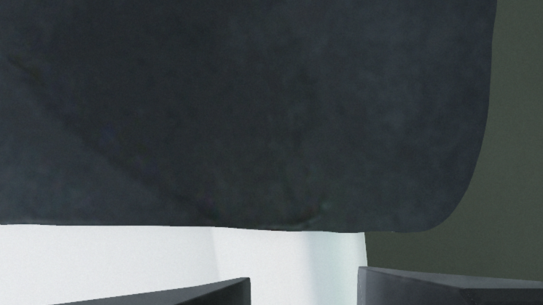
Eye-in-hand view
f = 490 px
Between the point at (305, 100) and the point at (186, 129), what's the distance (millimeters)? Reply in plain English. The 3D distance between the point at (305, 100) and the point at (186, 129) comes to 50 mm.
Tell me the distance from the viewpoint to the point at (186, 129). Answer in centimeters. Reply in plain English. Seen from the camera, the point at (186, 129) lies at a depth of 20.4 cm.
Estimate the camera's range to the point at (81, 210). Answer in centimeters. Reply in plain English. The range from the camera to the point at (81, 210) is 21.2 cm.
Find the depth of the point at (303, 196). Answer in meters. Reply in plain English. The estimated depth of the point at (303, 196) from the camera is 0.199 m.
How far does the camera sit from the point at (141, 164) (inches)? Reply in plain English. The camera sees the point at (141, 164) at a depth of 8.2 in.
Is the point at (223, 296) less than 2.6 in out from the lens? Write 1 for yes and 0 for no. 0
